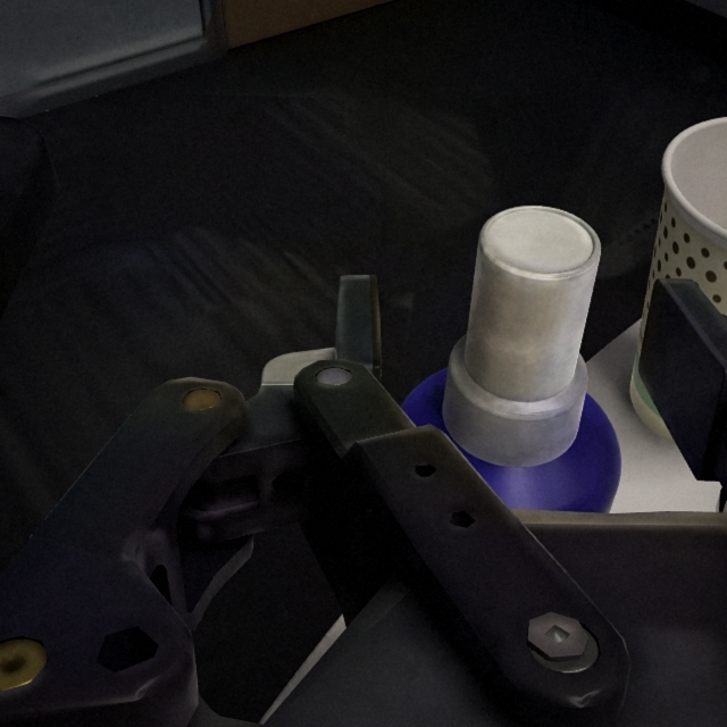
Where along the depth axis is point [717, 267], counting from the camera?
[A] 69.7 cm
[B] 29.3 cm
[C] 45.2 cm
[B]
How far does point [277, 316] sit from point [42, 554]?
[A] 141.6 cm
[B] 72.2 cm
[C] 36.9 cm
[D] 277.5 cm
[A]
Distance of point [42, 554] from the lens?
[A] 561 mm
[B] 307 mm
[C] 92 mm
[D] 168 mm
[C]
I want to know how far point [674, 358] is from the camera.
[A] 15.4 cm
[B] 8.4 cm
[A]
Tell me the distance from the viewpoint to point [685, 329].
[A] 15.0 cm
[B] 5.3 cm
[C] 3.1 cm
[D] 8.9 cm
[A]
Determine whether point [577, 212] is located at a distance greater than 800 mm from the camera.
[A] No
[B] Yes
[B]
